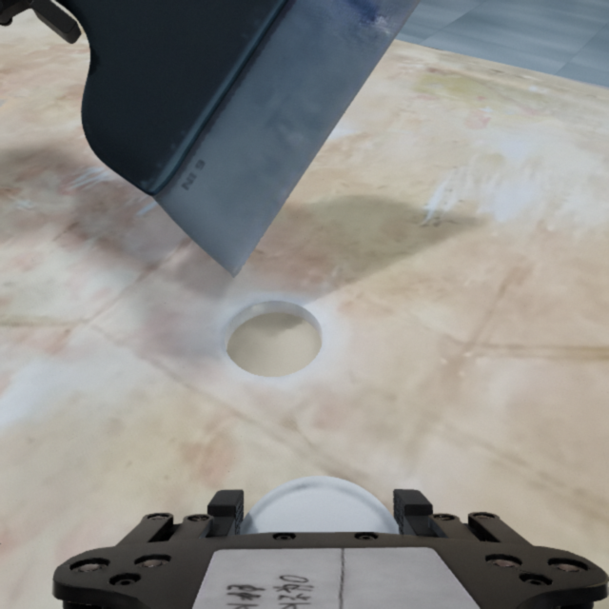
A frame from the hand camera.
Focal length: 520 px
Depth to the spot at pixel (56, 509), please. In centimeters, please.

21.3 cm

Is the camera more than 40 cm away from the spot at pixel (97, 9)?

No

Is the gap between the camera and the spot at pixel (244, 217) smaller than 60 cm?

Yes

The spot at pixel (136, 194) and the spot at pixel (558, 376): which is further from the camera?

The spot at pixel (136, 194)

Please tell me the depth of the spot at pixel (316, 102) as seen from the camera. In centimeters, please.

25.5 cm

Give me the depth of the spot at pixel (602, 332). In centimeters, please.

27.7 cm

